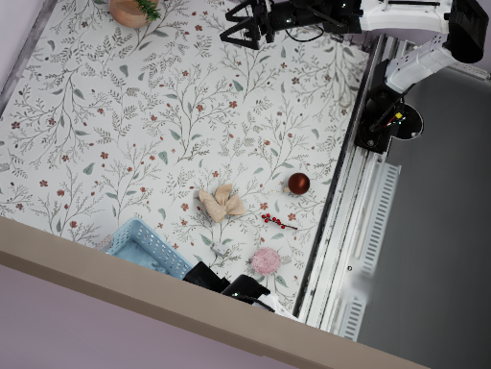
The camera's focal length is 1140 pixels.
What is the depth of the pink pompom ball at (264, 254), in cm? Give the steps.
Real size ≈ 5.3 cm
Edge pixels: (254, 254), (279, 256)
Size in the image = √((279 - 254)² + (256 - 254)²) = 25 px
Depth = focal length × real size / size in the image = 1140 × 5.3 / 25 = 241.7 cm
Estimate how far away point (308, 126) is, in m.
2.525
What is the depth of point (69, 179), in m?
2.352
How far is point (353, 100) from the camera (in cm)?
258.0
